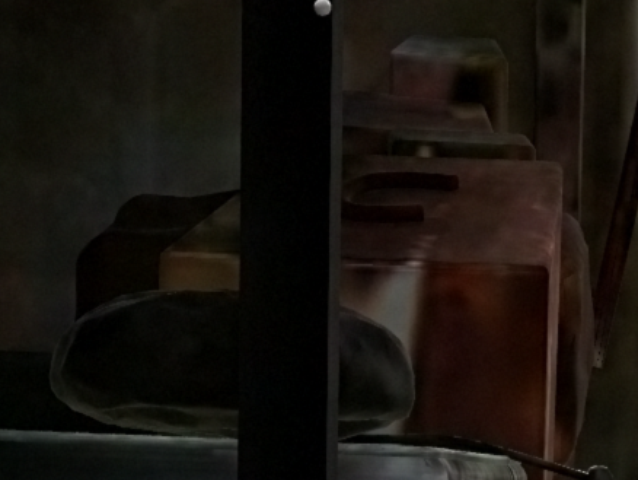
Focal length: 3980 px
**Need depth of the spot at (x=366, y=419) from the camera. In m, please.**
The range from the camera to the spot at (x=366, y=419) is 1.77 m.

**Checking: how far is the spot at (x=22, y=186) from my camera right now, in m?**
The z-distance from the camera to the spot at (x=22, y=186) is 3.27 m.

**What's the depth of the spot at (x=411, y=94) in this frame, in m?**
From the viewpoint of this photo, the spot at (x=411, y=94) is 2.85 m away.

**How far into the scene is the spot at (x=321, y=235), counting from the camera, in m?**
The range from the camera to the spot at (x=321, y=235) is 1.59 m.

**Camera-to-spot at (x=12, y=80) range, in m?**
The range from the camera to the spot at (x=12, y=80) is 3.25 m.

**What's the camera's distance to the spot at (x=210, y=209), in m?**
The depth of the spot at (x=210, y=209) is 2.85 m.

**How far from the camera would you say the spot at (x=541, y=129) is, in m?**
The spot at (x=541, y=129) is at a depth of 3.10 m.

